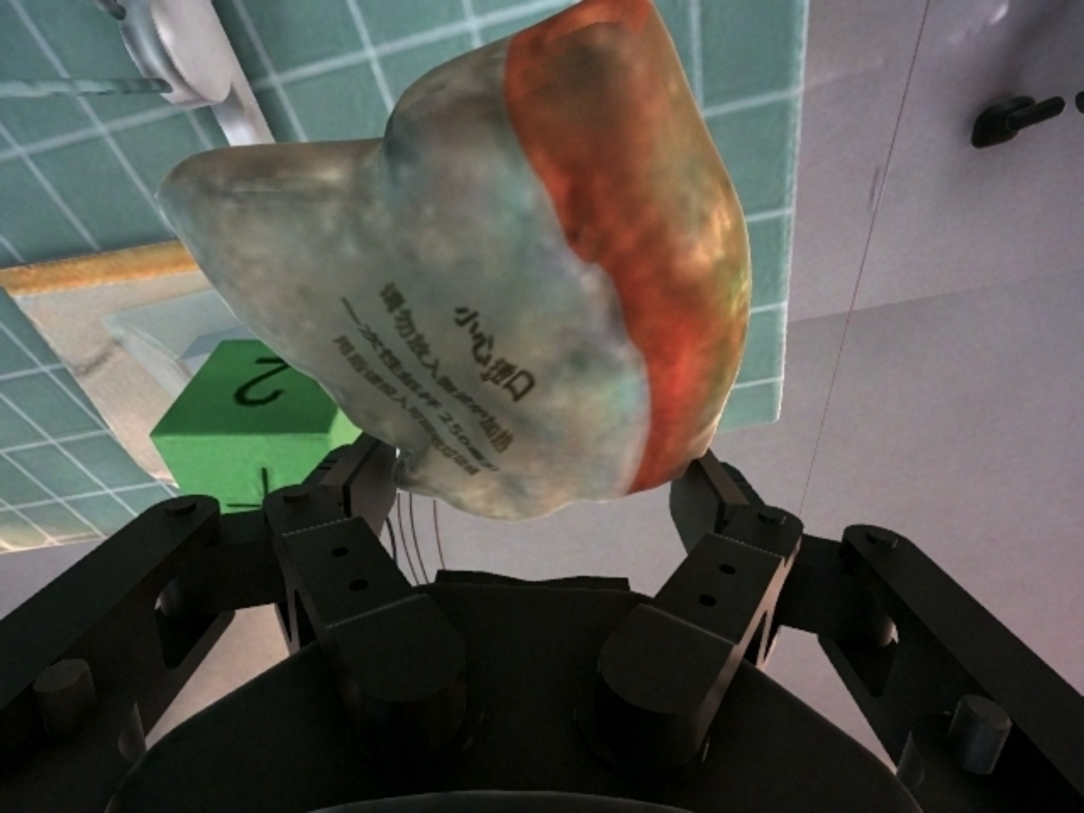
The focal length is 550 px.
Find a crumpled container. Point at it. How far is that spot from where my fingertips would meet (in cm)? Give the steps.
Where the fingertips would meet: pixel (535, 464), depth ≈ 15.5 cm
Crumpled container: pixel (419, 292), depth ≈ 9.9 cm
Ahead = object depth - fingertip depth = 9.9 - 15.5 = -5.6 cm
Right of the fingertips ≈ -2.0 cm
Down from the fingertips ≈ -3.7 cm
Total distance = √(ahead² + right² + down²) = √((-5.6)² + (-2.0)² + (-3.7)²) = 7.0 cm
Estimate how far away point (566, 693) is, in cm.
6.6
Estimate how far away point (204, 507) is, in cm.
10.1
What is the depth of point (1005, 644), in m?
0.077
